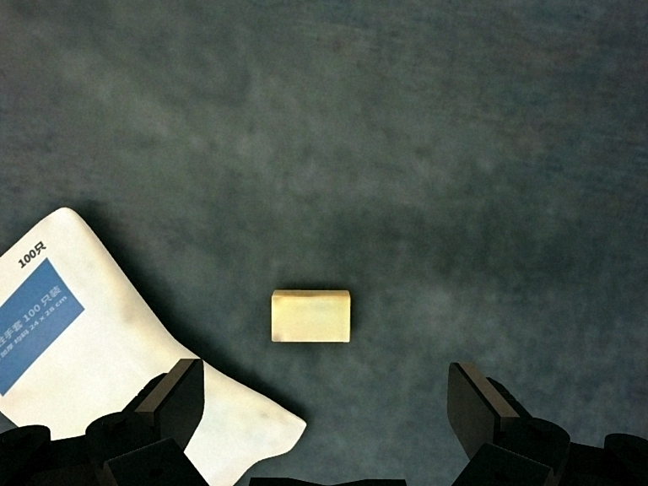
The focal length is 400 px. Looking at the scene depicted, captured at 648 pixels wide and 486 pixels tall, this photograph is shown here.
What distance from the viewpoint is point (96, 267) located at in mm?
198

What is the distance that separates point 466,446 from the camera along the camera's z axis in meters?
0.12

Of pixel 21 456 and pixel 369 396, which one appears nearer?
pixel 21 456

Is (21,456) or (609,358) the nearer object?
(21,456)

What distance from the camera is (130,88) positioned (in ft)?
0.69

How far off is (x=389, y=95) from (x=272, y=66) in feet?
0.21

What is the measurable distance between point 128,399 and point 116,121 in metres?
0.14

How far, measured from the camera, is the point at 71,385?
19.6 cm

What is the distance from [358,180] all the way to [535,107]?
101 mm

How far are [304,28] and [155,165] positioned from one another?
106mm

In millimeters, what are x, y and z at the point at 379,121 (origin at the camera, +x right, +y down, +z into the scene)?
(29, -65, 214)

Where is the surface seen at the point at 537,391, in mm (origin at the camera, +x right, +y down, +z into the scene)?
(123, 86, 232)

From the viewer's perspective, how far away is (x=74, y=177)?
21.6cm

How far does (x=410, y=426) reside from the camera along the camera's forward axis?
23.3 cm

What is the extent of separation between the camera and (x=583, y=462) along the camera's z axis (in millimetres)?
91

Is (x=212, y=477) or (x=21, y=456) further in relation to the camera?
(x=212, y=477)

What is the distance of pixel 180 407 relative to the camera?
117 millimetres
